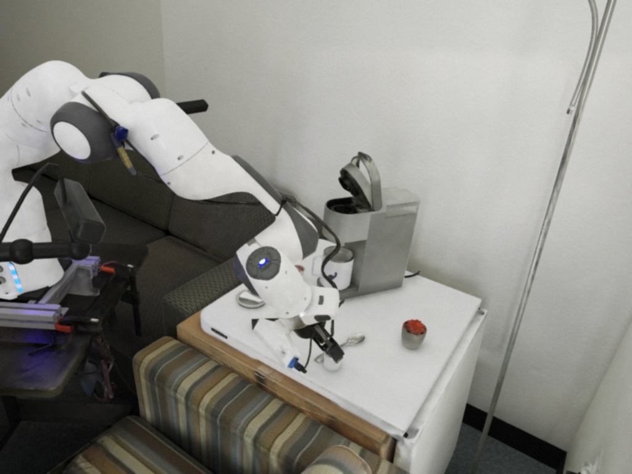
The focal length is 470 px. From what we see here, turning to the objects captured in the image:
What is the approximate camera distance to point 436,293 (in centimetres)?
143.1

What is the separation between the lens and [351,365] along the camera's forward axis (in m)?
1.120

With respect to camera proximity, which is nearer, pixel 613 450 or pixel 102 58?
pixel 613 450

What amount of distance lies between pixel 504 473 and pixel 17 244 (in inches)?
67.83

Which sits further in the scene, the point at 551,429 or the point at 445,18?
the point at 551,429

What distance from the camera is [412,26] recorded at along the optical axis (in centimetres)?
144.7

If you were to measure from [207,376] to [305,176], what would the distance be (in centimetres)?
97.4

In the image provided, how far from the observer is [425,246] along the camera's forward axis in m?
1.688

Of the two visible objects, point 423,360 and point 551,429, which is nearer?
point 423,360

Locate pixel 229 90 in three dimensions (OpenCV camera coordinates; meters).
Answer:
(-0.355, -0.605, 1.936)

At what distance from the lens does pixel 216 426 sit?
1.054 meters

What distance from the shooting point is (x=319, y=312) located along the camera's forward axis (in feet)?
2.996

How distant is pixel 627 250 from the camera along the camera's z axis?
1.335 metres

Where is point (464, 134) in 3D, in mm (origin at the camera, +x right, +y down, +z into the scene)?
(466, -321, 1475)

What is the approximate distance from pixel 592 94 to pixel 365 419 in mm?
1028

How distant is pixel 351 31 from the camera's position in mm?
1560

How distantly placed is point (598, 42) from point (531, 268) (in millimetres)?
519
